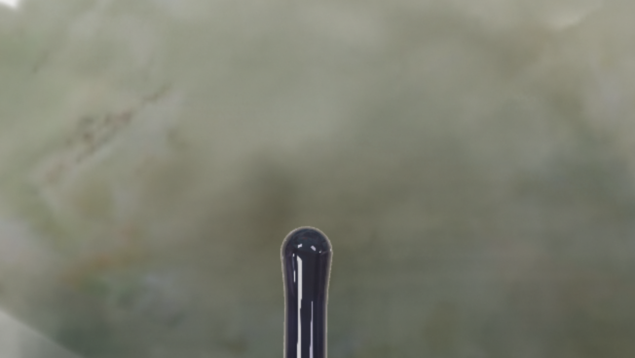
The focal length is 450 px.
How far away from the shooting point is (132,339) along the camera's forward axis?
3.30 inches

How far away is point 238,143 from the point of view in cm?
8.8

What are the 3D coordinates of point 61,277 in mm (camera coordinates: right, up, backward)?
(-49, -19, -84)

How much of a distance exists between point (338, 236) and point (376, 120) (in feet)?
0.079

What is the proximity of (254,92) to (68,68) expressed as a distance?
38mm

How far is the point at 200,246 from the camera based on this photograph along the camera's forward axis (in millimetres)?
86

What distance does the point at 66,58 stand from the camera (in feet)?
0.289

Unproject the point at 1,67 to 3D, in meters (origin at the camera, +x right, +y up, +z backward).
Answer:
(-0.063, 0.022, -0.087)

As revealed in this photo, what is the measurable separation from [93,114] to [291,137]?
40mm

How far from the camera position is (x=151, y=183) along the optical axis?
8.7cm

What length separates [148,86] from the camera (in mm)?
88

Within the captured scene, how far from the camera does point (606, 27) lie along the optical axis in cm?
9.3

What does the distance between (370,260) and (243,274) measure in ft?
0.080

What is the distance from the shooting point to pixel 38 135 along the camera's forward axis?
87 millimetres
